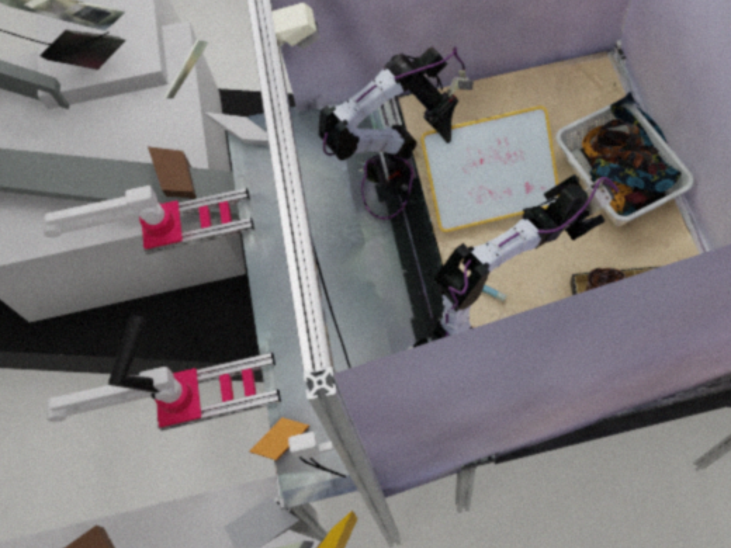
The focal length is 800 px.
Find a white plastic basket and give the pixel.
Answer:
[652,134]

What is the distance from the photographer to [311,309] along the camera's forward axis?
1173mm

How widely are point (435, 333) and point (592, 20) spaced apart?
3.646ft

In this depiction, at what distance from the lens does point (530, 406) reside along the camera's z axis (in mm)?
1707

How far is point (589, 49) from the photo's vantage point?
2.53m

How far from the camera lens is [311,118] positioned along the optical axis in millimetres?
2520

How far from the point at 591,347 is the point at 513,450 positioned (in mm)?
668

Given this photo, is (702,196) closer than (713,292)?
No

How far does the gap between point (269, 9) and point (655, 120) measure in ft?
4.70

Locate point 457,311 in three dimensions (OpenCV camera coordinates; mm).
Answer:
(212, 86, 1850)

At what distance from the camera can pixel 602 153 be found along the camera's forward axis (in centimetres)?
228.4

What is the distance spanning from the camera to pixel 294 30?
4.534 feet

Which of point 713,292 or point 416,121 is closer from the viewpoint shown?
point 713,292

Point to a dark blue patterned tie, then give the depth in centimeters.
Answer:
(640,176), 220.5 centimeters

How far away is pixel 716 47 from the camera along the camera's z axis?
1.91m

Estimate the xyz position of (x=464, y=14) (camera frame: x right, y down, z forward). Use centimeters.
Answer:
(28.4, -74.6, 228.6)

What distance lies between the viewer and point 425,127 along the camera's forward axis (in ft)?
8.12

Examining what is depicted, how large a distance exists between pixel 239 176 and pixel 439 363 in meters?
1.35

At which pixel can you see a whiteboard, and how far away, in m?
(478,156), 2.209 m

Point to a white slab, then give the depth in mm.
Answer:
(248, 134), 2484 mm

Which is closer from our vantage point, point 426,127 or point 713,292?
point 713,292

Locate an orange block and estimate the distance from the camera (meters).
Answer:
[277, 444], 2.069 meters
